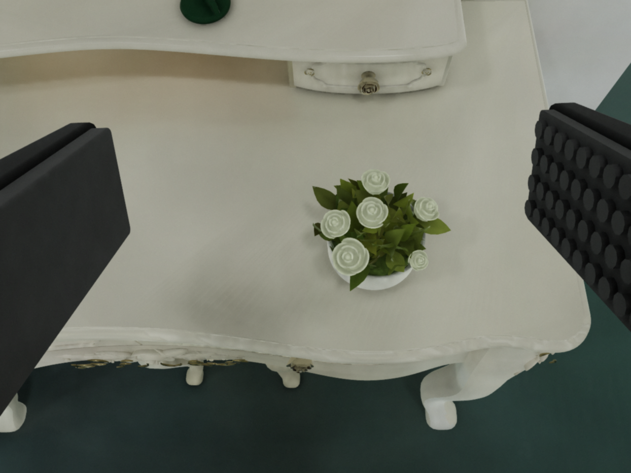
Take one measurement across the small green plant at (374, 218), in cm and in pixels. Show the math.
Physical size ≈ 10.3 cm
Edges: (353, 180), (407, 276)
Size in the image = √((407 - 353)² + (276 - 180)²) = 110 px
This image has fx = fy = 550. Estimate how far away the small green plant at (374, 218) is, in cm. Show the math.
Distance = focal length × physical size / size in the image = 550 × 10.3 / 110 = 51.5 cm
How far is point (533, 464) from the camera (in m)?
1.20
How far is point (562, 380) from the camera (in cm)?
126.4
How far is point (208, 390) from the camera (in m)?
1.27
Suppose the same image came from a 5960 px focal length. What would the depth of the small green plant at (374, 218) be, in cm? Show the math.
Distance = focal length × physical size / size in the image = 5960 × 10.3 / 110 = 558.1 cm
